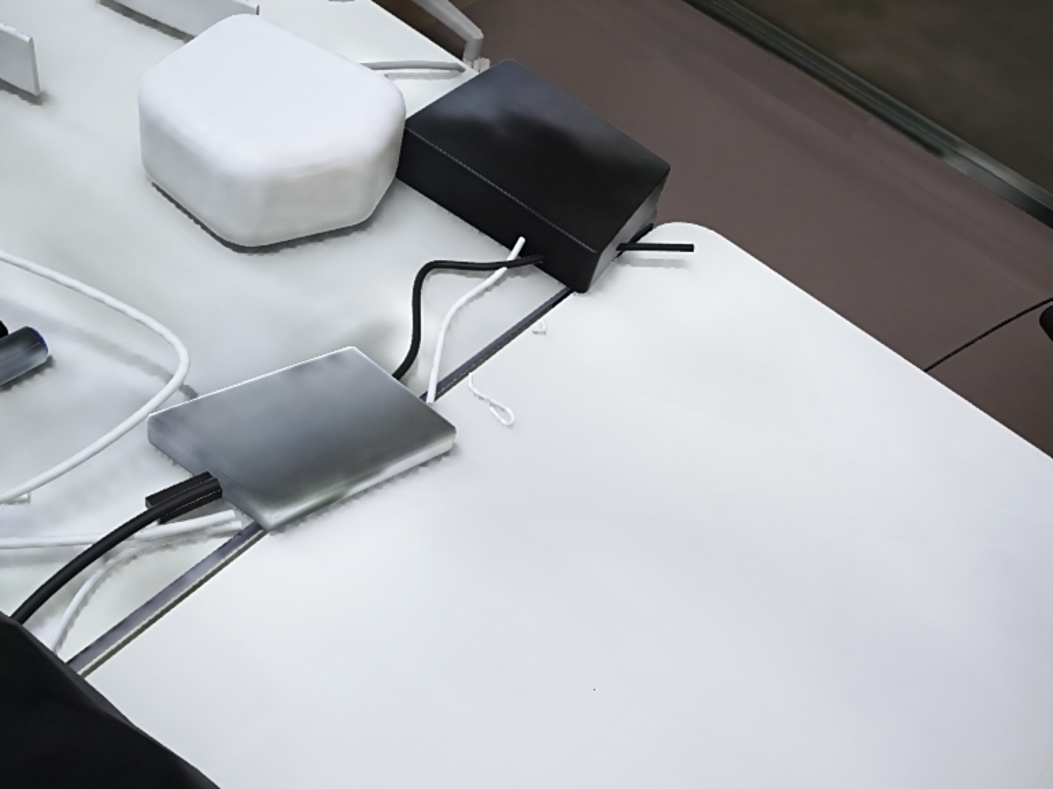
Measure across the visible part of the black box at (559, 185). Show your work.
Real size ≈ 15.1 cm
Edges: (430, 103), (634, 233)
Apparent size = √((634 − 430)² + (233 − 103)²) = 242 px
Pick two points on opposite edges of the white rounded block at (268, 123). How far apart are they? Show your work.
Real size ≈ 14.7 cm
Edges: (138, 123), (404, 123)
Apparent size = 404 − 138 = 266 px
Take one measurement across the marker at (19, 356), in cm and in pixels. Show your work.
Real size ≈ 1.9 cm
Edges: (8, 335), (26, 370)
Apparent size = √((26 − 8)² + (370 − 335)²) = 39 px
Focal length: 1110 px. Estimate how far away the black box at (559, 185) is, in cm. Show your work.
Distance = focal length × real size / apparent size = 1110 × 15.1 / 242 = 69.3 cm
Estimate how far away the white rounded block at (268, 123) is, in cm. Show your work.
Distance = focal length × real size / apparent size = 1110 × 14.7 / 266 = 61.3 cm
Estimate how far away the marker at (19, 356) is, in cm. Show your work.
Distance = focal length × real size / apparent size = 1110 × 1.9 / 39 = 54.1 cm
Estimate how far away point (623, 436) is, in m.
0.61
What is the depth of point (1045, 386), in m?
1.84
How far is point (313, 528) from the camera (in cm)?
53.4
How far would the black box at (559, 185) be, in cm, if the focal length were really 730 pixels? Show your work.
Distance = focal length × real size / apparent size = 730 × 15.1 / 242 = 45.5 cm
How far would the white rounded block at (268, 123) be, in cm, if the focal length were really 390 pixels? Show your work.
Distance = focal length × real size / apparent size = 390 × 14.7 / 266 = 21.6 cm
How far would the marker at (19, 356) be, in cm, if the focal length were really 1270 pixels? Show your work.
Distance = focal length × real size / apparent size = 1270 × 1.9 / 39 = 61.9 cm
